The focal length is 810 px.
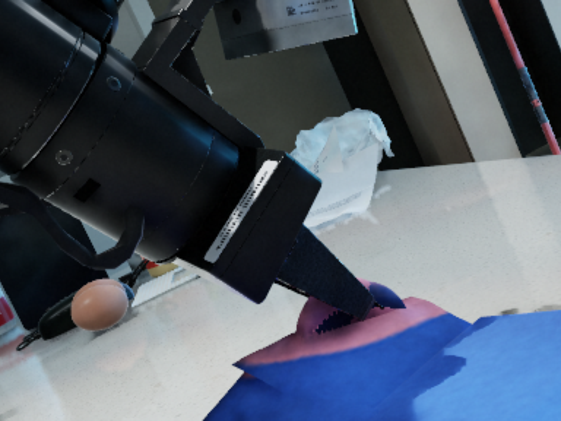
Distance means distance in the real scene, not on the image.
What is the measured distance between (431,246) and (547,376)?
1.092 feet

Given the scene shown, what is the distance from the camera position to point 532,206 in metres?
0.57

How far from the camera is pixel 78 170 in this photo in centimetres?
27.6

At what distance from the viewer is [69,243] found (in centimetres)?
28.1

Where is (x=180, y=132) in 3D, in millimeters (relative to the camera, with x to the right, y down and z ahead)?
(-35, -28, 289)

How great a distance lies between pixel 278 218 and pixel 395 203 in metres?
0.54

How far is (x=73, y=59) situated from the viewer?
26.9 centimetres

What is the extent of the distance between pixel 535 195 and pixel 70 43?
41.9 centimetres

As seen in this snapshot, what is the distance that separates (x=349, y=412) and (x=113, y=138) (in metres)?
0.13

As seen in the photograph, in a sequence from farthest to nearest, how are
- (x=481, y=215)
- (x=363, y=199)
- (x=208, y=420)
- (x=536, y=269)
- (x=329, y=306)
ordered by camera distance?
(x=363, y=199) > (x=481, y=215) > (x=536, y=269) > (x=329, y=306) > (x=208, y=420)

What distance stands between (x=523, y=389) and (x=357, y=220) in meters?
0.56

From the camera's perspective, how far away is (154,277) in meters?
1.04

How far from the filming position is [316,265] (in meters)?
0.33

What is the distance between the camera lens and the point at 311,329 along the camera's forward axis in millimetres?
345

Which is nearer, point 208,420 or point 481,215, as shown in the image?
point 208,420

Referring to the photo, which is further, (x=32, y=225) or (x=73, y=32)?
(x=32, y=225)

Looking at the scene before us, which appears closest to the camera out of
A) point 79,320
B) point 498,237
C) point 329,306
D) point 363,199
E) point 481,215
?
point 329,306

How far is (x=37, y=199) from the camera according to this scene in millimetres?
276

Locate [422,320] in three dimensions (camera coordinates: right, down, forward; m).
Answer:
(0.062, 0.048, 0.355)

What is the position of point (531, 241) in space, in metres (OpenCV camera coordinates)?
(0.154, 0.019, 0.495)

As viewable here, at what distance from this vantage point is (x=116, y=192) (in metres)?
0.28

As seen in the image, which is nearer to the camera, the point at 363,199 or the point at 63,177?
the point at 63,177
